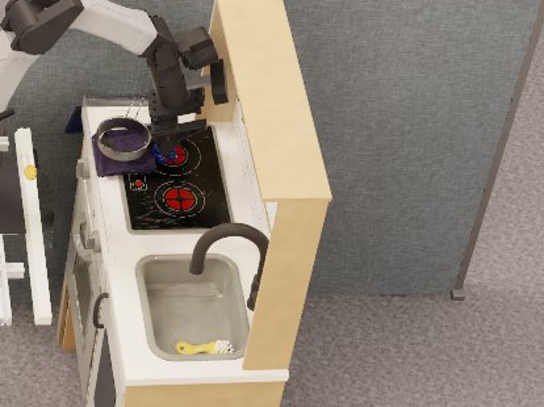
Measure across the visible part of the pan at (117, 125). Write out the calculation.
Physical size ≈ 9.2 cm
Opposite edges: (96, 133), (145, 125)
Size in pixels = √((145 - 96)² + (133 - 125)²) = 50 px
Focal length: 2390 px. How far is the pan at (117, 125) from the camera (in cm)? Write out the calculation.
Depth = focal length × physical size / size in pixels = 2390 × 9.2 / 50 = 439.8 cm
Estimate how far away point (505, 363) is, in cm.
505.2
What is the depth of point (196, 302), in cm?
424.5
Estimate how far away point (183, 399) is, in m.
4.088
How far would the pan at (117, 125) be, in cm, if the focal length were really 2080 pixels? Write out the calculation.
Depth = focal length × physical size / size in pixels = 2080 × 9.2 / 50 = 382.7 cm
